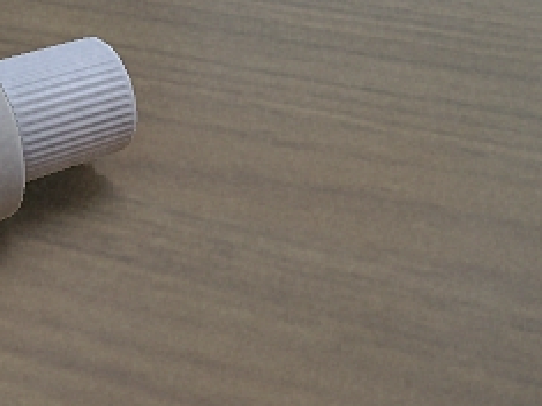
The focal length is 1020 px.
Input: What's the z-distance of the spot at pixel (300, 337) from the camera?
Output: 0.12 m
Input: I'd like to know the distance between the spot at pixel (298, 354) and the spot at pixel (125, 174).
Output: 0.04 m
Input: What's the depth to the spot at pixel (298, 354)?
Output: 0.12 m
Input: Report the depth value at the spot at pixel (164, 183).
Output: 0.15 m
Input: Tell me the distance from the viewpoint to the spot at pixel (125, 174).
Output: 0.15 m
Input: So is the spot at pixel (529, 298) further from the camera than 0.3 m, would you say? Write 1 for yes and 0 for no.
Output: 0
